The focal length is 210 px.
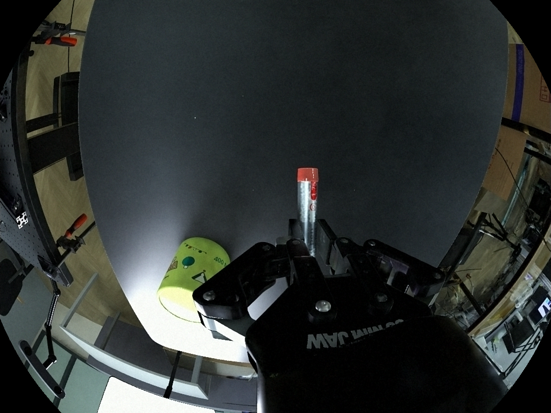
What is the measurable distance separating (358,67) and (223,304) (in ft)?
0.809

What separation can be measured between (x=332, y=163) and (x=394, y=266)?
15.6 cm

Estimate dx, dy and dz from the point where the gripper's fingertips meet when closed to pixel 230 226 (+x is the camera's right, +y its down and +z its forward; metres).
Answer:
(-0.087, 0.008, 0.104)

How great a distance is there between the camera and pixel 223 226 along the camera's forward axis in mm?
274

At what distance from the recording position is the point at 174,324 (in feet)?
1.374

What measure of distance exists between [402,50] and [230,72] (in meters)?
0.206

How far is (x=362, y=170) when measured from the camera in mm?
237

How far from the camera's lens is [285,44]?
168mm

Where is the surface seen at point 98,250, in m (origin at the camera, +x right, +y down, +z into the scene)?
(-1.530, 0.380, 1.281)

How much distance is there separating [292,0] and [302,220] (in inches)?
9.20

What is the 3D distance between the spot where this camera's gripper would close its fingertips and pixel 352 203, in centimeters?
11.9

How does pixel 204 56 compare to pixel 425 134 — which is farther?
pixel 425 134

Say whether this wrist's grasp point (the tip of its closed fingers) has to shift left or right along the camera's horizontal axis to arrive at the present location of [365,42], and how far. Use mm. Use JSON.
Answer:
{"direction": "right", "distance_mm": 75}

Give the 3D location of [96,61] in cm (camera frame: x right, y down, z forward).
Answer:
(-24.3, -19.8, 15.0)

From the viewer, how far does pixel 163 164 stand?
0.229 metres

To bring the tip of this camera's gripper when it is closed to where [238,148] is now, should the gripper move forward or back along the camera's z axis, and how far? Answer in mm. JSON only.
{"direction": "forward", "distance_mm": 53}

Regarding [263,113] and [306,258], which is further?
[263,113]

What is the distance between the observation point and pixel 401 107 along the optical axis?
197 millimetres

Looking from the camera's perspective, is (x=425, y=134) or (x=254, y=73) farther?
(x=425, y=134)

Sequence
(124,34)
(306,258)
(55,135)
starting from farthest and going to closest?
1. (55,135)
2. (124,34)
3. (306,258)

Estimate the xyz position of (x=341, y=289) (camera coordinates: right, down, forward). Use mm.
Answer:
(30, 38, 85)

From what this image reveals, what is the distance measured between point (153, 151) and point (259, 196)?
14.8 cm

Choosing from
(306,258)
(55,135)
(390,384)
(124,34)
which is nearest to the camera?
(390,384)

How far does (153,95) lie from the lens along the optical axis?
0.616ft

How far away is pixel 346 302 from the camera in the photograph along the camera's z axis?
77 millimetres

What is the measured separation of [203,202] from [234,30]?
21.3 centimetres

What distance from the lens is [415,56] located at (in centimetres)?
16.2
